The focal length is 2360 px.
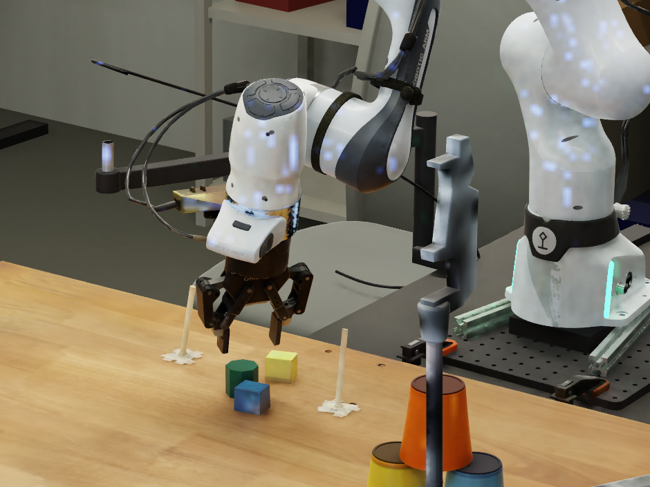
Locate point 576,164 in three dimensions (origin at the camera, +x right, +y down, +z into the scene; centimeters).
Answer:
(32.0, -10.1, 300.0)

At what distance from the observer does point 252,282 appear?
2793 mm

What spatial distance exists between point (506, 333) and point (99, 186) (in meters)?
0.573

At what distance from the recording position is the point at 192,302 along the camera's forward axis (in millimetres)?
2962

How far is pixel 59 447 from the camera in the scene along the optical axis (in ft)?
8.945

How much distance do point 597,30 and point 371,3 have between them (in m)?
1.263

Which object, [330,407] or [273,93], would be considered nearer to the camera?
[273,93]

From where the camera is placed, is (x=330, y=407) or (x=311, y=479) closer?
(x=311, y=479)

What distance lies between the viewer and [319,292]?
3.845 metres

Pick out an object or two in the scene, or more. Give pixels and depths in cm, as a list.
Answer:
- yellow block (276, 365): 291.6 cm
- blue cube (249, 400): 282.0 cm
- taped upright stick (327, 406): 284.3 cm

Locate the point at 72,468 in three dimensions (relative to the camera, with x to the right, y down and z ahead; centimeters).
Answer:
(-28.7, 25.5, 267.4)

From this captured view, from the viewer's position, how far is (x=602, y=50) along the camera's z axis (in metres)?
2.902

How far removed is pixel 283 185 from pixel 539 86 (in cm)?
46.7

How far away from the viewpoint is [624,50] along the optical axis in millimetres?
2902

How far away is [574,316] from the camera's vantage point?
10.009 ft

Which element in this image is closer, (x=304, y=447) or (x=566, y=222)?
(x=304, y=447)

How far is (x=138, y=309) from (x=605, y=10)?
2.441 feet

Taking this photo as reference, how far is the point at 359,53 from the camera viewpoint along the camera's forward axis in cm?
414.9
